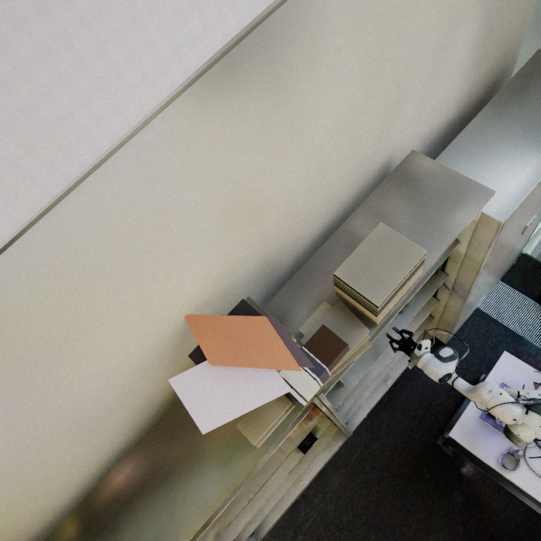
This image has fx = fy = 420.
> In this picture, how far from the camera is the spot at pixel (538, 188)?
~1.84 metres
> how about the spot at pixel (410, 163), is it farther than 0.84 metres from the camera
yes
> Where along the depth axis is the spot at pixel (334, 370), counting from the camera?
~1.40 metres
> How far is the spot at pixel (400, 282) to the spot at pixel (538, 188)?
~1.01 metres
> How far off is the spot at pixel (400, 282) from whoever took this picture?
~1.32 metres
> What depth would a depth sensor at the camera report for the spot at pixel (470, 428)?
~2.32 metres
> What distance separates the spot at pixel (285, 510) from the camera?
~2.98 metres
